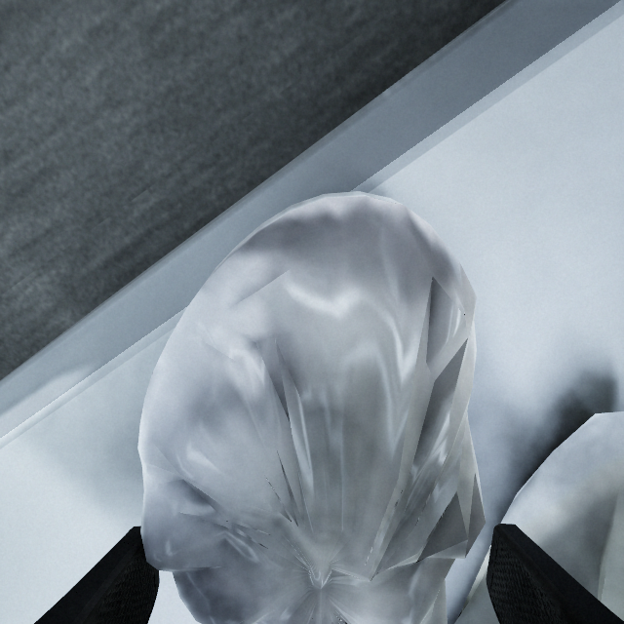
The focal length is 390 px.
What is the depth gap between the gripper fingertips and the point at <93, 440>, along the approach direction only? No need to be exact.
0.03 m.
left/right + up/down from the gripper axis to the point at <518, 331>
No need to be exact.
Right by 0.06 m / up by 0.06 m.
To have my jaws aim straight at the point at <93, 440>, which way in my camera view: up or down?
Up.
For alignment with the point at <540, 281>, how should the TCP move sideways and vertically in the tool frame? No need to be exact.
Right by 0.06 m / up by 0.07 m.
